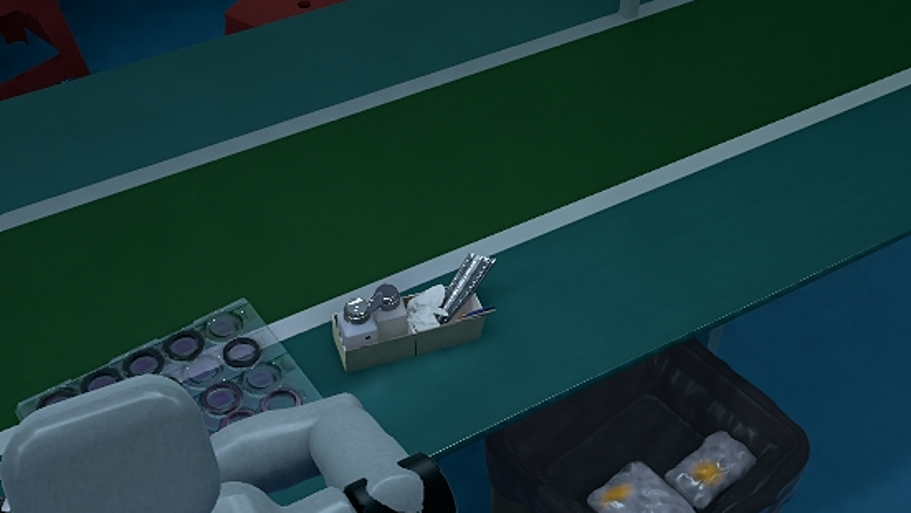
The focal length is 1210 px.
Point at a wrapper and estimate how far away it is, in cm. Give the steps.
Location: (710, 464)
Endpoints: (694, 451), (726, 487)
Size in the image = sqrt((726 - 694)**2 + (487 - 451)**2) = 48 px
True size ~ 8.2 cm
Distance = focal length * true size / size in the image = 1210 * 8.2 / 48 = 206.7 cm
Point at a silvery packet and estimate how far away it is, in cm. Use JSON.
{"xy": [622, 497], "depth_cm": 200.1}
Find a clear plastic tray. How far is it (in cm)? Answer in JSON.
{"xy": [252, 384], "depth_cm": 181.1}
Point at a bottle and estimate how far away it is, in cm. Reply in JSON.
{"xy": [361, 335], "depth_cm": 180.1}
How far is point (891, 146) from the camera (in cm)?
230.0
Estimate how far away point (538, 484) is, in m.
1.942
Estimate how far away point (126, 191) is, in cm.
208.8
